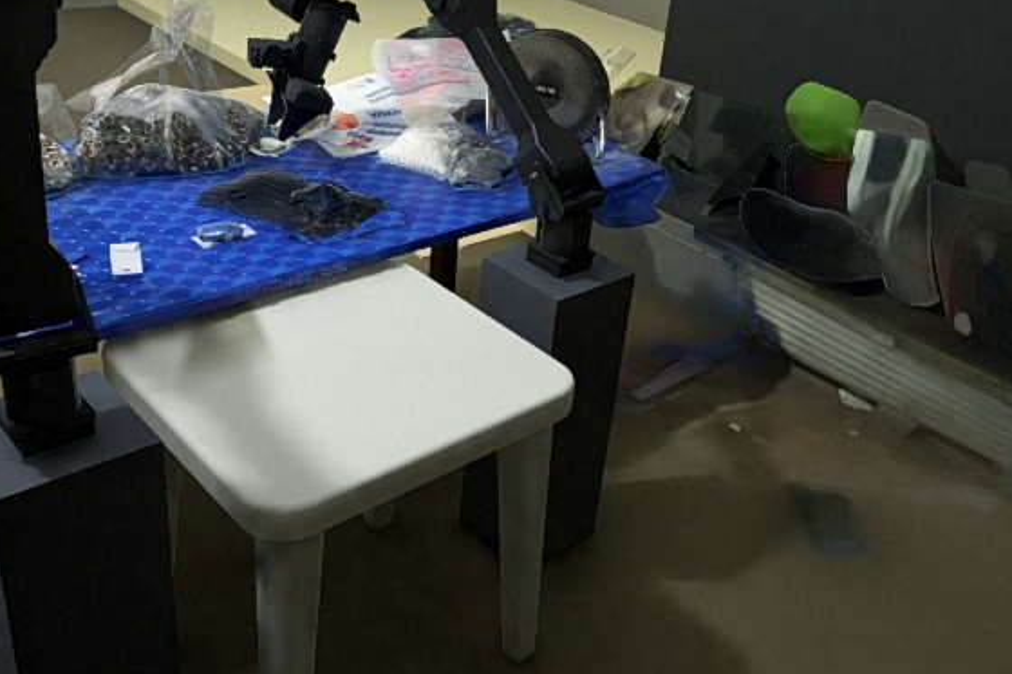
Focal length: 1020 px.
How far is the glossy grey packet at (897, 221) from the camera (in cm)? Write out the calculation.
True size ≈ 32.8 cm
Opposite edges: (887, 290), (914, 117)
Size in the image = √((914 − 887)² + (290 − 117)²) = 175 px
Distance from the camera = focal length × true size / size in the image = 1020 × 32.8 / 175 = 191.2 cm
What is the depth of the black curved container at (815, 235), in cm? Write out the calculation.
True size ≈ 27.4 cm
Opposite edges: (739, 217), (878, 262)
Size in the image = √((878 − 739)² + (262 − 217)²) = 146 px
Distance from the camera = focal length × true size / size in the image = 1020 × 27.4 / 146 = 191.4 cm
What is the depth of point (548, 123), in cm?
126.5
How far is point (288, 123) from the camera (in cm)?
147.3
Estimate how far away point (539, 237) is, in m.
1.30
